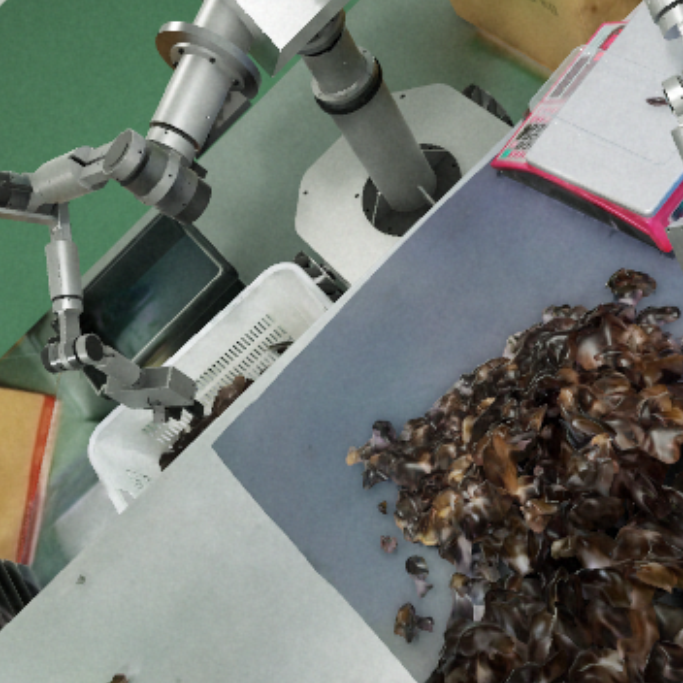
quick check: point [672, 8] or point [571, 14] closer to cam? Format: JSON
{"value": "point [672, 8]"}
quick check: point [319, 497] or point [633, 476] closer to cam? Format: JSON
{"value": "point [633, 476]"}
quick check: point [280, 165] or point [462, 340] closer to cam? Format: JSON
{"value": "point [462, 340]"}
Estimate the camera's range to point [596, 487]. I need it in m. A rough figure will do. Format: JSON
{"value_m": 1.0}
Between point [462, 340] and point [319, 497], how far is it, in m? A rough figure will do. Format: JSON
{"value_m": 0.3}
Could you work out the distance between point [633, 476] and point [672, 8], in m? A rough figure will do. Format: JSON
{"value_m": 0.6}
